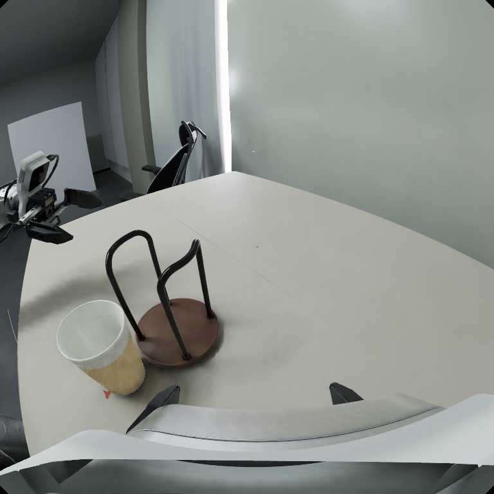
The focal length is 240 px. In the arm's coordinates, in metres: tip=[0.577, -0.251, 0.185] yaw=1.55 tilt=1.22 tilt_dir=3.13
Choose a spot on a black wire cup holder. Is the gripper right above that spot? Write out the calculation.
Black wire cup holder: at (182, 323)
Going straight down, the gripper lands at: (253, 432)
Error right in the picture ≈ -0.085 m
Error up in the picture ≈ 0.124 m
Picture right, in the arm's axes = (cos(yaw), sin(yaw)) = (cos(1.55), sin(1.55)) = (0.021, 1.000)
Picture up, in the arm's axes = (-sin(yaw), cos(yaw)) = (-1.000, 0.021)
Move = error right · picture right + error up · picture up = -0.085 · (0.021, 1.000) + 0.124 · (-1.000, 0.021) = (-0.126, -0.082) m
Target = tip + move = (0.577, -0.251) + (-0.126, -0.082) = (0.451, -0.333) m
Distance to move = √((-0.126)² + (-0.082)²) = 0.150 m
Lined up (within 0.02 m)? 0.150 ≥ 0.02, so no
